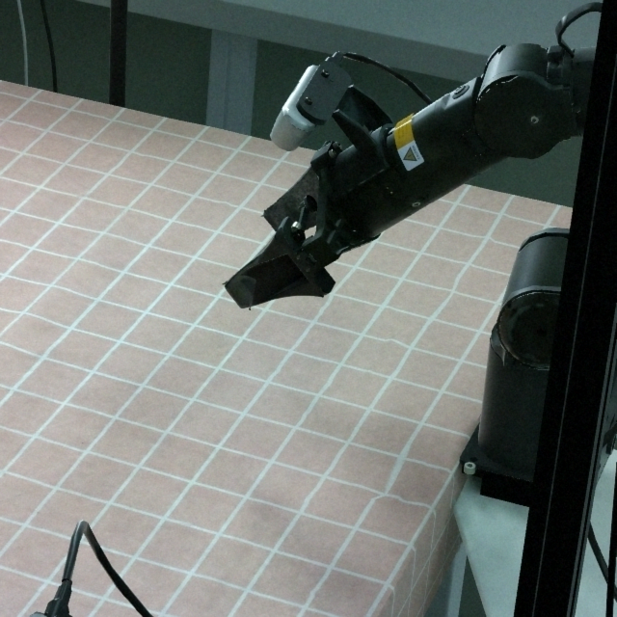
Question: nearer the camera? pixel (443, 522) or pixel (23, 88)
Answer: pixel (443, 522)

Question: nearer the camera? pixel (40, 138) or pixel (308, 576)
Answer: pixel (308, 576)

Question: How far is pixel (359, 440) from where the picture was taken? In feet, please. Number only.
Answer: 5.6

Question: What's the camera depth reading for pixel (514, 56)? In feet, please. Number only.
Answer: 5.2

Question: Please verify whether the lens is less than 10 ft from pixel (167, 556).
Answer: Yes

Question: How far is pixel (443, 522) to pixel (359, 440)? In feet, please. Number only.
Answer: 0.3

